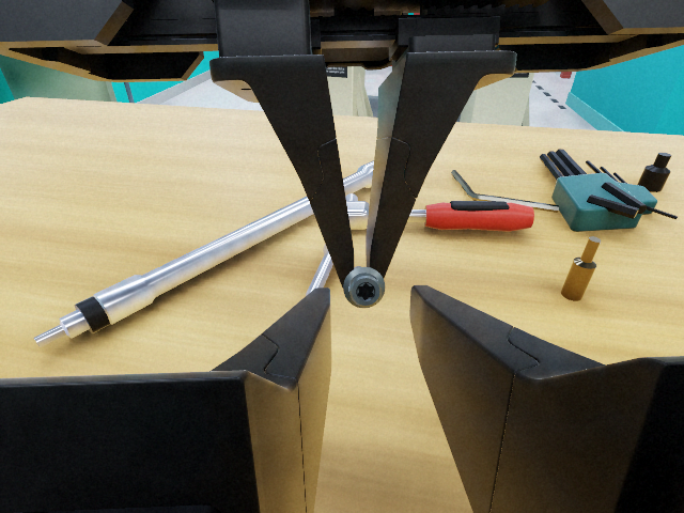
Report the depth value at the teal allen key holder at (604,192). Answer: It's 0.317 m away.
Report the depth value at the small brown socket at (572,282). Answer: It's 0.235 m away.
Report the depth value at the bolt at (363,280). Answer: It's 0.119 m away.
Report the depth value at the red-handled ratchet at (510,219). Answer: It's 0.290 m away.
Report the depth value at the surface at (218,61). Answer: It's 0.096 m away.
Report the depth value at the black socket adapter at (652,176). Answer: It's 0.359 m away.
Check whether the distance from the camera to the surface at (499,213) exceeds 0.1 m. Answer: yep
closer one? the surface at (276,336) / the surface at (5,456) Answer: The surface at (5,456) sits closer.
